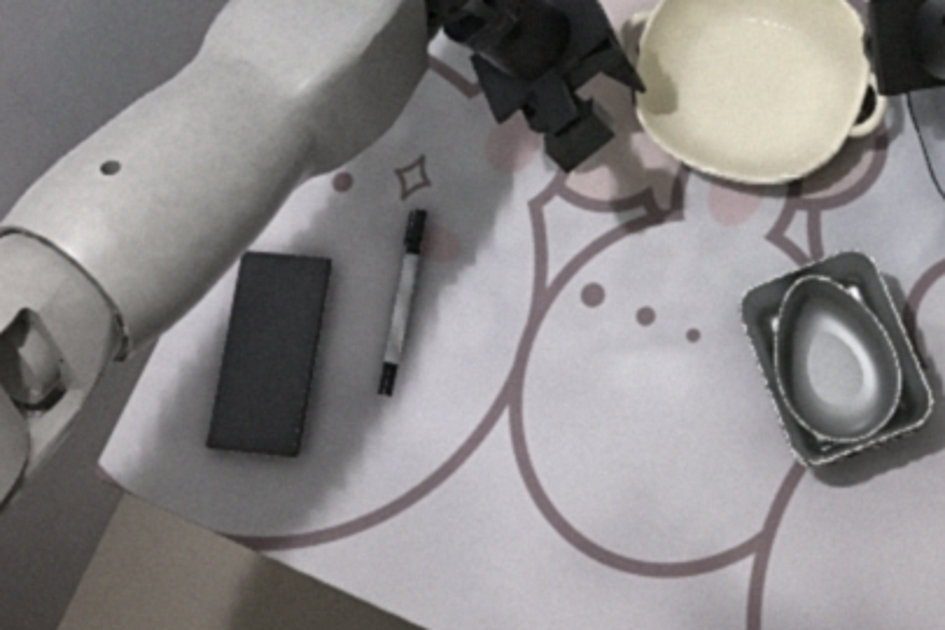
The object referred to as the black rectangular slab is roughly 0.15 m long.
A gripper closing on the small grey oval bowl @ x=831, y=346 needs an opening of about 0.08 m.
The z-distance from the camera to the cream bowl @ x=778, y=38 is 1.36 m.
